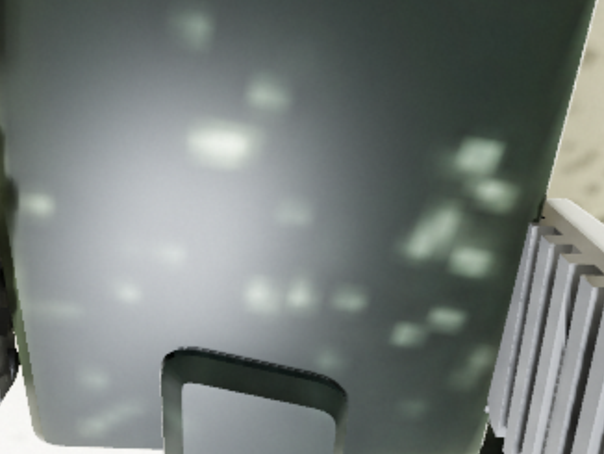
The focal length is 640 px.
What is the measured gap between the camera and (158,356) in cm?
6.8

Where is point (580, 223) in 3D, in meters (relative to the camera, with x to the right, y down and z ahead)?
(0.026, 0.000, 0.062)

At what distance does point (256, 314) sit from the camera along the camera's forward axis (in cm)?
6.6

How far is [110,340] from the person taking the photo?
67 millimetres

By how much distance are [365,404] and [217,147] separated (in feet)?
0.11

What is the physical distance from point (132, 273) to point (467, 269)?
0.03 metres

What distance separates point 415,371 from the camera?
0.231ft

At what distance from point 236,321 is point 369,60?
30 millimetres

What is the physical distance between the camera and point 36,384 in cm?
7.0

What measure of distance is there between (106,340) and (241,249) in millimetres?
18

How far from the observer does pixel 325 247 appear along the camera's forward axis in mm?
62

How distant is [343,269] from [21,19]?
36 mm

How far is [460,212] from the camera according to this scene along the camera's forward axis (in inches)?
2.39

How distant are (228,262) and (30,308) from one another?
0.02m

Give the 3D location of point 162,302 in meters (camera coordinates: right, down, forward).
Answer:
(-0.014, 0.008, 0.065)

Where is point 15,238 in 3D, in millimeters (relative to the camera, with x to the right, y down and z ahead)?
(-27, 1, 60)

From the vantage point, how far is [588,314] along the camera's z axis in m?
0.05

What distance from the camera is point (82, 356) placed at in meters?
0.07
